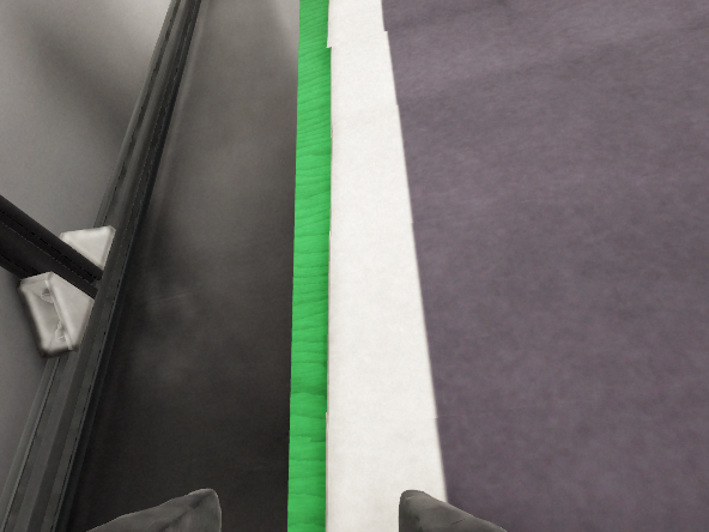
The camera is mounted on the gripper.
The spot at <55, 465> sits 0.203 m from the camera.
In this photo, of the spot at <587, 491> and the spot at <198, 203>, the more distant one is the spot at <198, 203>.
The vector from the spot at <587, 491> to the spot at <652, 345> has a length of 0.037 m.
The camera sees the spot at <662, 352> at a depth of 0.104 m.
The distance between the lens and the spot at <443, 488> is 0.102 m.
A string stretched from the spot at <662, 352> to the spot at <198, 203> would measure 0.274 m.
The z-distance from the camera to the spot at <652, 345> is 0.106 m.
